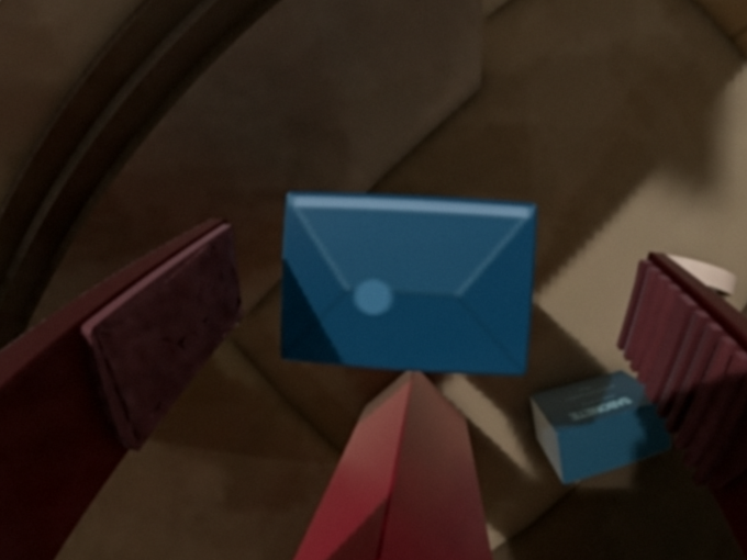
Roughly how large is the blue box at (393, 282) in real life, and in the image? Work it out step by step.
Physical size ≈ 5.5 cm
Edge pixels: (282, 276), (532, 290)
Apparent size = √((532 - 282)² + (290 - 276)²) = 250 px
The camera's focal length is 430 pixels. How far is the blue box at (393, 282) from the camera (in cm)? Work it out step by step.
Depth = focal length × physical size / apparent size = 430 × 5.5 / 250 = 9.5 cm
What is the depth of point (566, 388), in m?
0.267
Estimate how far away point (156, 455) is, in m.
0.144
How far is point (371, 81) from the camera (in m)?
0.173
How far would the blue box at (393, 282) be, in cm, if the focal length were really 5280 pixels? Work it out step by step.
Depth = focal length × physical size / apparent size = 5280 × 5.5 / 250 = 116.2 cm
